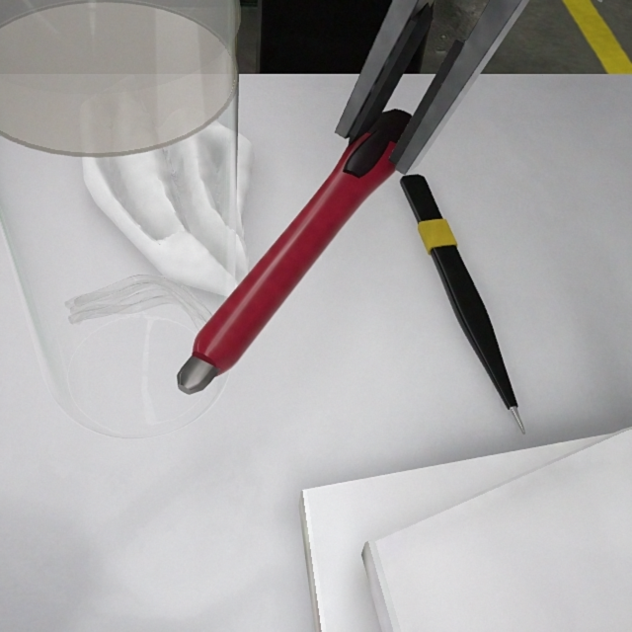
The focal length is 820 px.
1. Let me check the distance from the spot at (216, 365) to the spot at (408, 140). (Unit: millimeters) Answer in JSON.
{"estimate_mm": 96}
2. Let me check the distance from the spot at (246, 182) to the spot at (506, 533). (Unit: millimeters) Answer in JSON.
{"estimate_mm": 181}
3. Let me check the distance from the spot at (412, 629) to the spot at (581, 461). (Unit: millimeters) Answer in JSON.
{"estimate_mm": 73}
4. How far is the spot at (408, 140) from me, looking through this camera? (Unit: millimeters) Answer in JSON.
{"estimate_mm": 251}
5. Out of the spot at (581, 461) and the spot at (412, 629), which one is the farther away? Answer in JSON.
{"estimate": "spot at (581, 461)"}
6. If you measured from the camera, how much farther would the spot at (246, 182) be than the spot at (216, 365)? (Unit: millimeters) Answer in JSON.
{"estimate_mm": 127}
